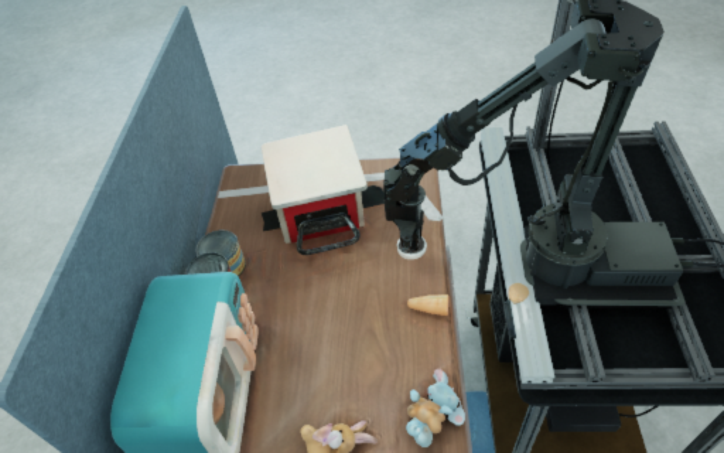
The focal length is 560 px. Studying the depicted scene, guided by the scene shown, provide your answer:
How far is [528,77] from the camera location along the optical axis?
59.1 cm

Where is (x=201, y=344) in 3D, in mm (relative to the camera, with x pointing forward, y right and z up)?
(639, -182, -134)

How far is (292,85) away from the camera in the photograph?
7.721ft

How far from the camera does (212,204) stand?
3.301 ft

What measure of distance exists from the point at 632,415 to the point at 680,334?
0.482 m

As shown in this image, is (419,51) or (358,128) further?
(419,51)

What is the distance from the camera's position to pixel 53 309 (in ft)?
1.756

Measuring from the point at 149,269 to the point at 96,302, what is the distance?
0.436 ft

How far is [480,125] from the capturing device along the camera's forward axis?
2.110ft

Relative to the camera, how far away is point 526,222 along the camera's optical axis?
36.84 inches

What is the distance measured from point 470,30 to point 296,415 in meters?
2.198

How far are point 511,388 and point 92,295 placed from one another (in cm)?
93.5

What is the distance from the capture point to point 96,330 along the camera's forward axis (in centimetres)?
61.1

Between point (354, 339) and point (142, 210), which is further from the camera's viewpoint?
point (354, 339)

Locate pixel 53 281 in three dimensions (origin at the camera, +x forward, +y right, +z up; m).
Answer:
(0.544, -0.299, -0.053)

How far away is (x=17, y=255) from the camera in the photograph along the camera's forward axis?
6.034 ft
